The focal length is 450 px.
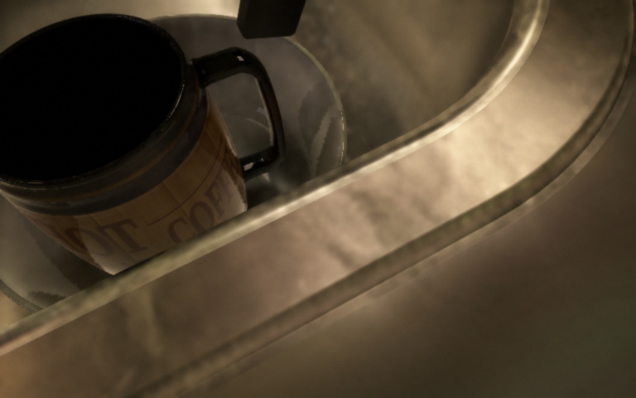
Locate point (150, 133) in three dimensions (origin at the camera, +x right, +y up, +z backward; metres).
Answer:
(-0.098, 0.038, -0.262)

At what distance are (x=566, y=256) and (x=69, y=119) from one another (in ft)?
0.740

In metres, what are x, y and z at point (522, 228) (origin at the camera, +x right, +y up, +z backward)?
(0.047, -0.007, -0.104)

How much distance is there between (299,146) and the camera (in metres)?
0.272

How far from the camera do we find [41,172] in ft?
0.711

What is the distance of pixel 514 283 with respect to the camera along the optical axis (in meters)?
0.098

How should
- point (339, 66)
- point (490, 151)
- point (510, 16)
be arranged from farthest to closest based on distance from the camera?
point (339, 66)
point (510, 16)
point (490, 151)

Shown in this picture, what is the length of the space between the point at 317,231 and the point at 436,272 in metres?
0.028

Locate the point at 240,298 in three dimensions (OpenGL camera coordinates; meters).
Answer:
(-0.016, -0.021, -0.095)

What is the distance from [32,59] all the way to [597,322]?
0.728 feet

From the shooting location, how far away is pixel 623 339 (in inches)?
3.64

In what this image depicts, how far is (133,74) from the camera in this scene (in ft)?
0.731

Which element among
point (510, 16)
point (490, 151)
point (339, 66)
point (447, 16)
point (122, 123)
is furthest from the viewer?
point (339, 66)

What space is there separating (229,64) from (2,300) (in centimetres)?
18.9

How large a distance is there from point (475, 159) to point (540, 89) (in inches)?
1.15

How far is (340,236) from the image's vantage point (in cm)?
10.1

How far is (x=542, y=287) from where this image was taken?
0.321 feet

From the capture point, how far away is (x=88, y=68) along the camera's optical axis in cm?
21.3

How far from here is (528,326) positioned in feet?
0.309

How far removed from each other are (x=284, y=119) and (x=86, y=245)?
137 millimetres

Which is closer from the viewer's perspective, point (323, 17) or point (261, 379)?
point (261, 379)

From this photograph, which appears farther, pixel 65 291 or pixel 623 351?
pixel 65 291

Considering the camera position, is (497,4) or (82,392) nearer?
(82,392)
